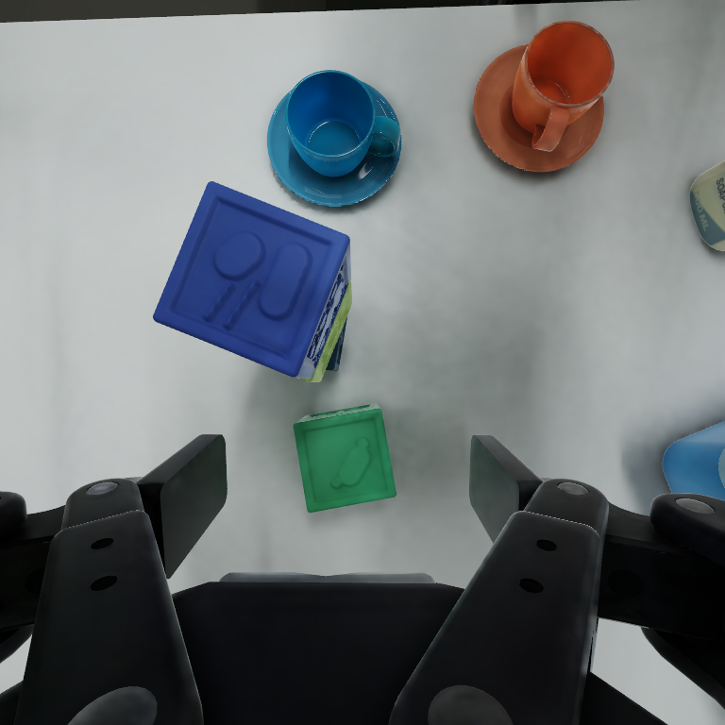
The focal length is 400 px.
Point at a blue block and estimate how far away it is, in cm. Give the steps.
Pixel: (254, 263)
Edge pixels: (180, 249), (337, 313)
Size in pixels = √((337 - 180)² + (313 - 249)²) = 170 px
Physical size ≈ 6.3 cm
Depth = focal length · physical size / size in pixels = 400 · 6.3 / 170 = 14.8 cm
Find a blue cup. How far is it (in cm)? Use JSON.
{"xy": [331, 115], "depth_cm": 29.0}
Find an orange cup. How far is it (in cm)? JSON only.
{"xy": [560, 96], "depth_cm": 29.7}
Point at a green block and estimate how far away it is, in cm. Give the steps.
Pixel: (336, 451)
Edge pixels: (335, 410), (352, 504)
Size in pixels = √((352 - 335)² + (504 - 410)²) = 96 px
Physical size ≈ 5.8 cm
Depth = focal length · physical size / size in pixels = 400 · 5.8 / 96 = 24.2 cm
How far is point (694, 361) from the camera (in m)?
0.296
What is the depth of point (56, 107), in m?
0.297
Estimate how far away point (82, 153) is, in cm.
29.5
